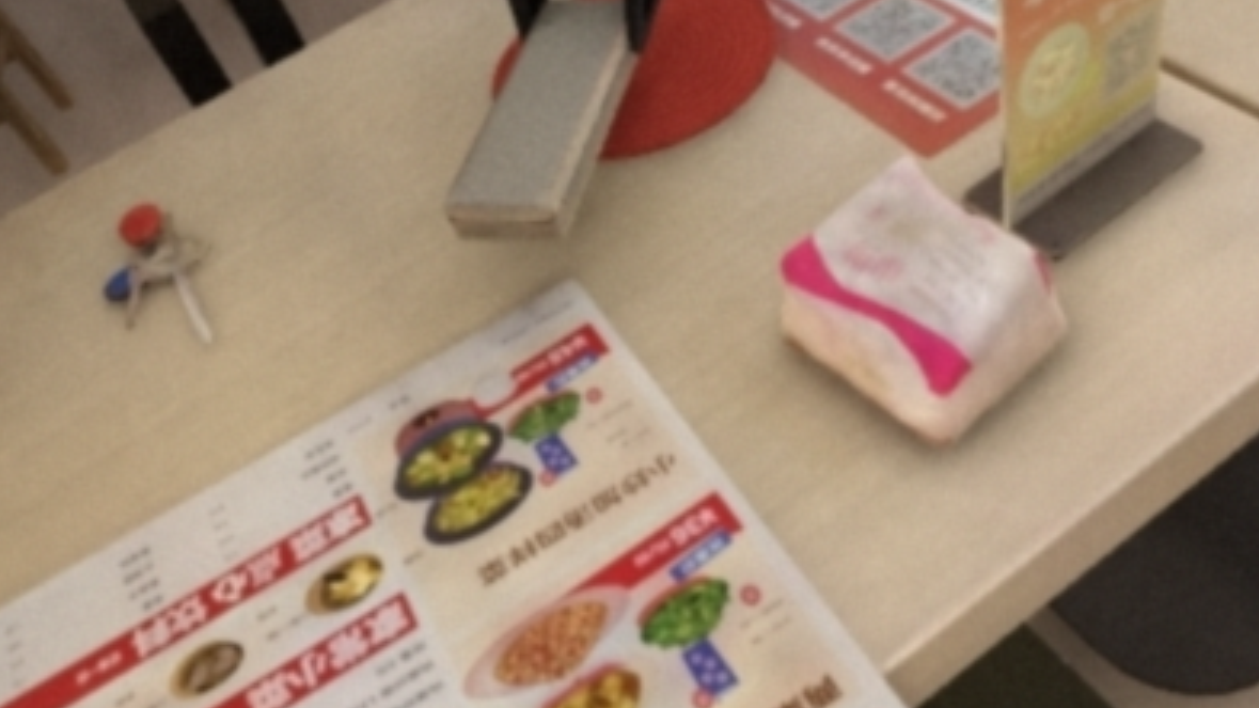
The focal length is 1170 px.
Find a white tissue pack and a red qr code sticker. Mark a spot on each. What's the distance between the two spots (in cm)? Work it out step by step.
White tissue pack: pixel (930, 344), depth ≈ 45.9 cm
Red qr code sticker: pixel (847, 11), depth ≈ 69.7 cm
Difference across the image ≈ 18.4 cm
Depth difference = 69.7 − 45.9 = 23.8 cm
Total distance = √(difference across the image² + depth difference²) = √(18.4² + 23.8²) = 30.1 cm
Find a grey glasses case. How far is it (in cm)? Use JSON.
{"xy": [575, 75], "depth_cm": 60.0}
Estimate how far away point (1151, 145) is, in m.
0.559
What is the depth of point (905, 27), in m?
0.674
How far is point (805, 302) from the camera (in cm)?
49.7
